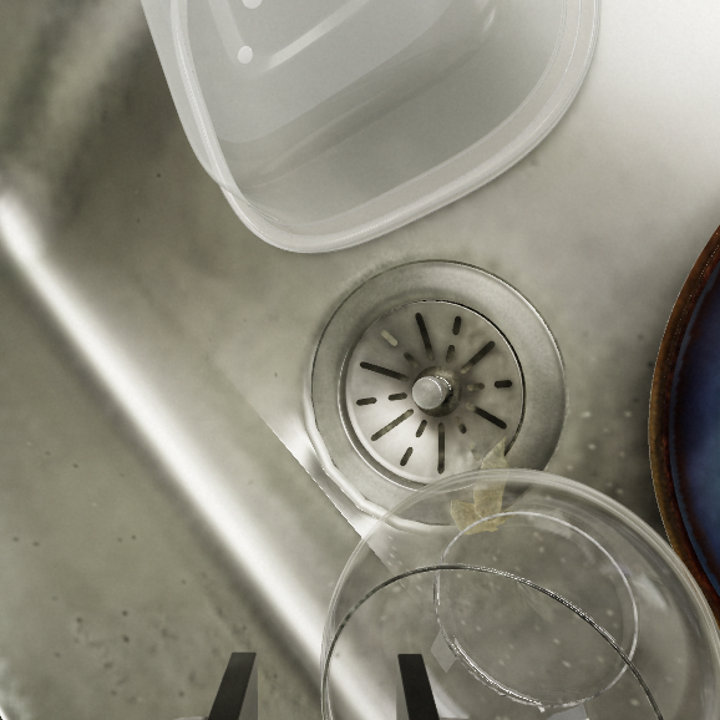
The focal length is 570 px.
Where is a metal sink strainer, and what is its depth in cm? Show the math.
Position in the image: (412, 363)
Edge pixels: (347, 414), (519, 364)
Apparent span = √((519 − 347)² + (414 − 364)²) = 179 px
Real span ≈ 8.3 cm
Distance = focal length × real span ÷ apparent span = 570 × 8.3 ÷ 179 = 26.4 cm
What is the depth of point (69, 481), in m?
0.251
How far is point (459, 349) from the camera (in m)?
0.256
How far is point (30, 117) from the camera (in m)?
0.307
